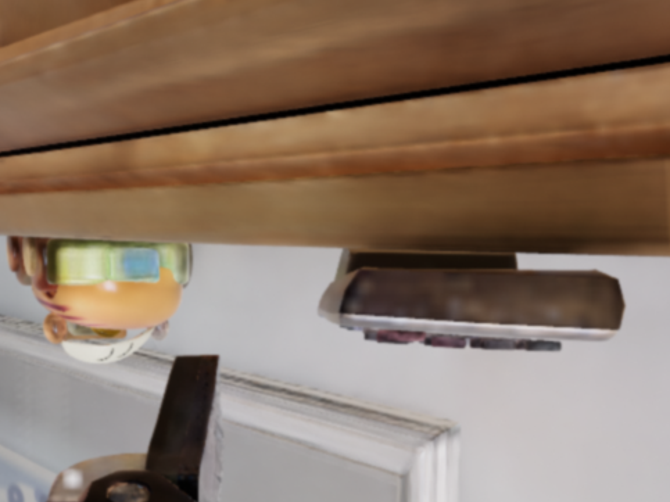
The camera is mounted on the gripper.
Operator: Farther one, the remote control @ x=423, y=286 or point x=165, y=113?
Robot: point x=165, y=113
Operator: Depth check: is point x=67, y=388 in front of point x=622, y=136 from the camera's point of view? Reply YES or NO.
Robot: NO
Operator: If you stretched a string from the remote control @ x=423, y=286 straight to point x=509, y=103, how long would it be? [mm]
Robot: 63
Operator: distance camera point x=570, y=125
[mm]
Robot: 212
Operator: Range to point x=124, y=468? [mm]
Robot: 127
Operator: Point x=509, y=103 and point x=258, y=43: which is further from the camera?
Robot: point x=258, y=43
